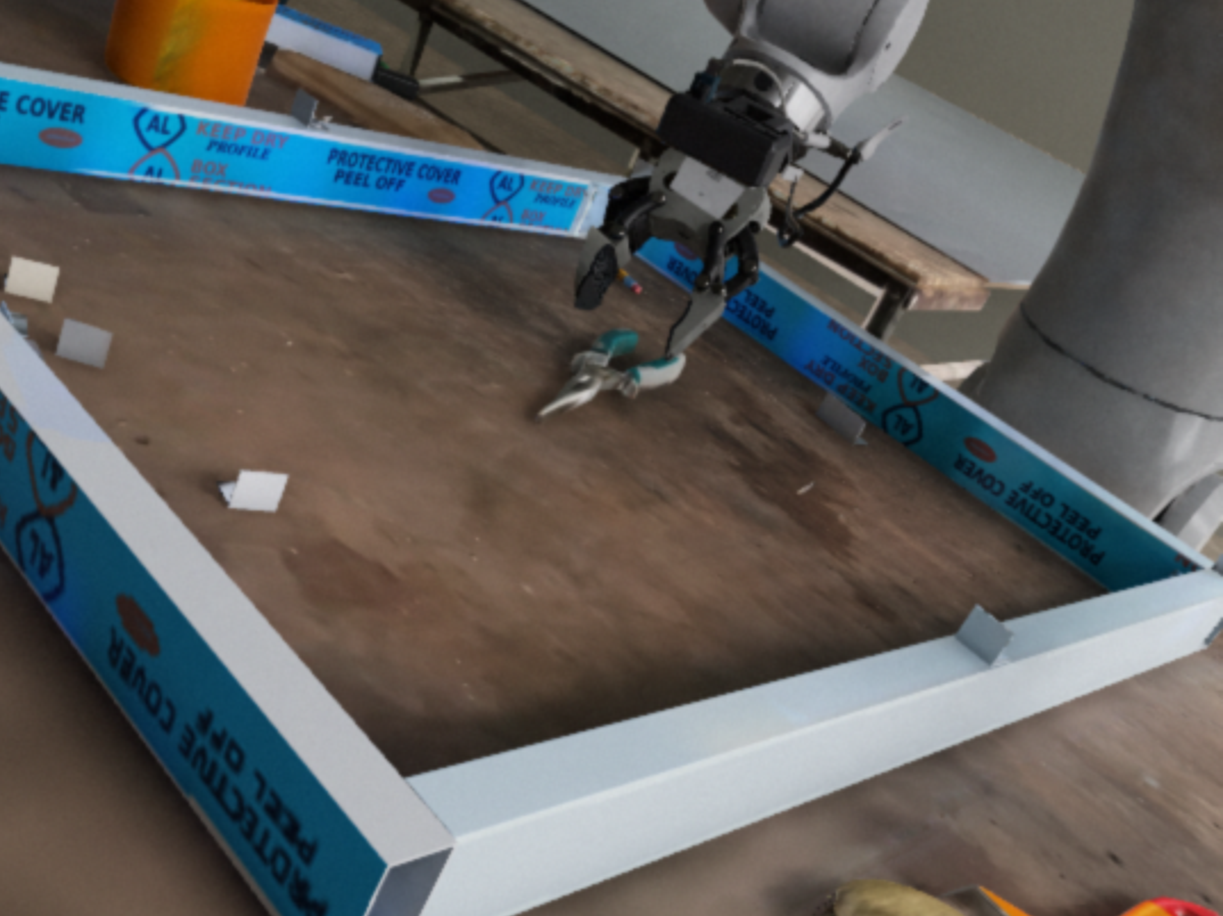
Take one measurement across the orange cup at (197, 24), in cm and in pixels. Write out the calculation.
Actual span ≈ 11.2 cm
Edge pixels: (114, 7), (266, 38)
Apparent span = sqrt((266 - 114)^2 + (38 - 7)^2) = 155 px
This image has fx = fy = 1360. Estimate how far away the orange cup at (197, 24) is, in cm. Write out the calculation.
Distance from the camera = focal length * actual span / apparent span = 1360 * 11.2 / 155 = 98.3 cm
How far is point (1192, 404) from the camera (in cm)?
105.7
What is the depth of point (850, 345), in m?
1.056
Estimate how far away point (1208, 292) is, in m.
1.016
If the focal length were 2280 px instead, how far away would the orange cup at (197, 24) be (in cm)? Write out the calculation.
Distance from the camera = focal length * actual span / apparent span = 2280 * 11.2 / 155 = 164.7 cm
